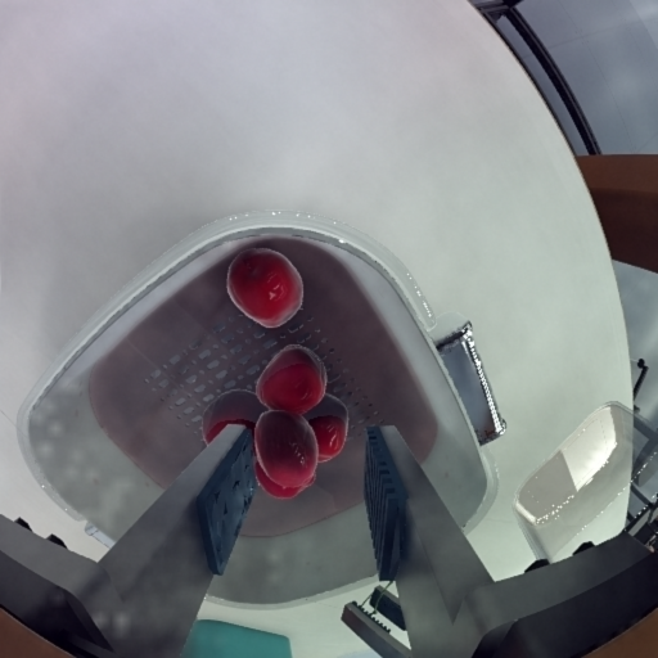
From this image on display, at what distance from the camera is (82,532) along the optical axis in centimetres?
19.3

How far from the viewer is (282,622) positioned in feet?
0.929

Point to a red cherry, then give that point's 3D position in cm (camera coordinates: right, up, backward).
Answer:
(297, 455), at (-1.1, -4.4, -10.7)

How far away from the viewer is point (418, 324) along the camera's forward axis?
7.4 cm

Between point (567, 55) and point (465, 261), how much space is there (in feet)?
4.904

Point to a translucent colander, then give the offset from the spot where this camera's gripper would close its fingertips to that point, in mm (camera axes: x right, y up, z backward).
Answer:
[472,423], offset (49, 12, 5)

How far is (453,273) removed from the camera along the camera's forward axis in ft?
0.491

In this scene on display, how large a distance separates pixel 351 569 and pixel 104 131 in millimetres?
237

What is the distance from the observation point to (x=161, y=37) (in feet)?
0.300

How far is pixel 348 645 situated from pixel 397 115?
26.61 inches

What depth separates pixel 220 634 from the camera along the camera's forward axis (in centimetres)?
25.2

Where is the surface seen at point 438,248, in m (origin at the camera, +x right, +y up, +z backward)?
(0.052, 0.038, -0.145)

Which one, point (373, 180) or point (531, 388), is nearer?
point (373, 180)

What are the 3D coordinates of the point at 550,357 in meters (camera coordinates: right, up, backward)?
(0.147, -0.019, -0.178)

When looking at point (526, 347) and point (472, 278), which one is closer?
point (472, 278)

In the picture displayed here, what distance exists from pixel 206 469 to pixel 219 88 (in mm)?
143

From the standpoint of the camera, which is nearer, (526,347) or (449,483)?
(449,483)

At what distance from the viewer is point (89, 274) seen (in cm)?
12.7

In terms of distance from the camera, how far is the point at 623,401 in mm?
216
